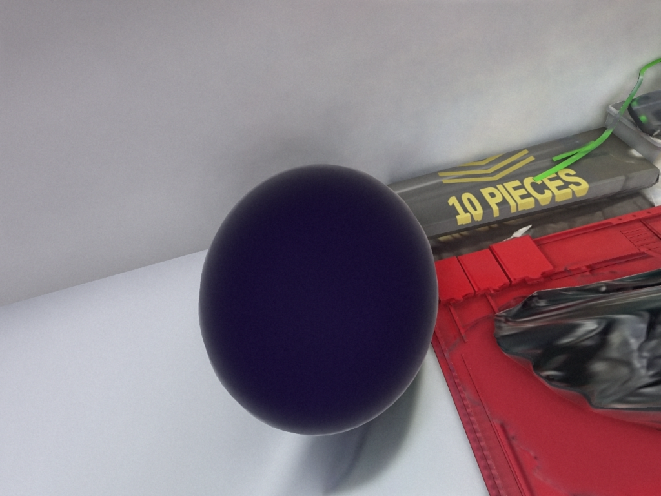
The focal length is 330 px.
### The spot at pixel (242, 225) — depth in millimeters? Digits only.
273

### From where this photo was taken, how far away is the green strap at (589, 147) in millimeters? Digits only.
438

### So is the dark rounded ball at (298, 250) further from the camera than 400 mm, would you say?
Nope

### The spot at pixel (505, 321) and the spot at pixel (41, 161): which one is nearer to the camera?
spot at pixel (505, 321)

### How far from the camera would you say the spot at pixel (553, 414) is in millimeters? Digits only.
301

